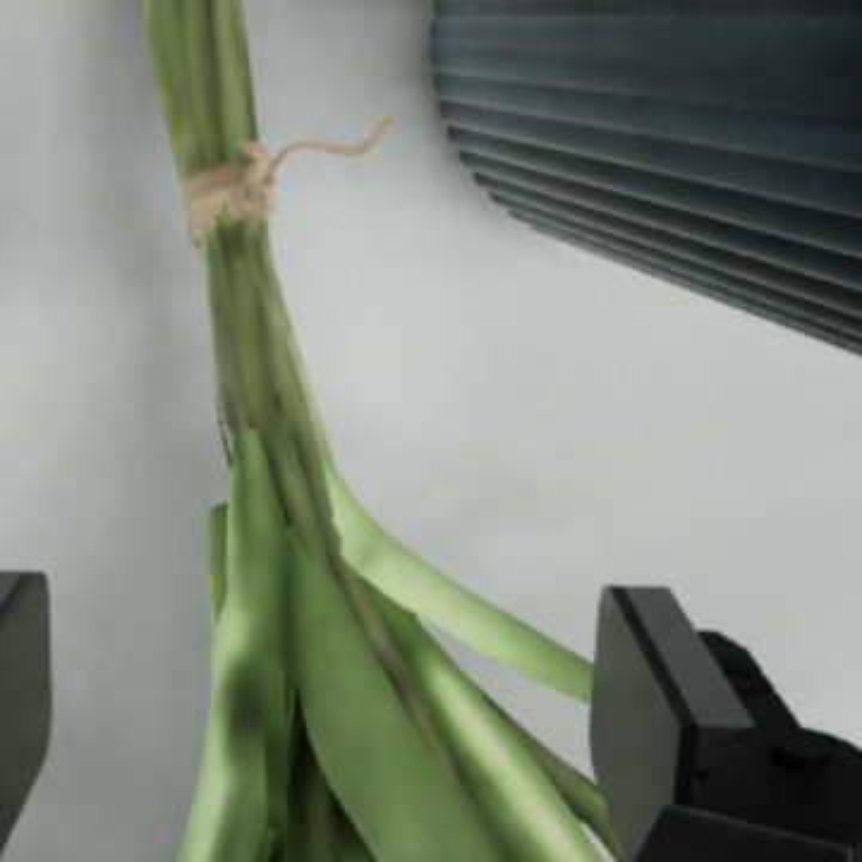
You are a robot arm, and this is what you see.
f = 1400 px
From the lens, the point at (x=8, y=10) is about 30 cm away.
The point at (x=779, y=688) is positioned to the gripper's right.
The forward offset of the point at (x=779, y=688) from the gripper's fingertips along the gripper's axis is 22 cm.
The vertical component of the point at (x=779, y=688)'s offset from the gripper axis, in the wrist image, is 11 cm down.
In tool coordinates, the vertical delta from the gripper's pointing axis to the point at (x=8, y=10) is 8 cm up.
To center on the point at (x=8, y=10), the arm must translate left.
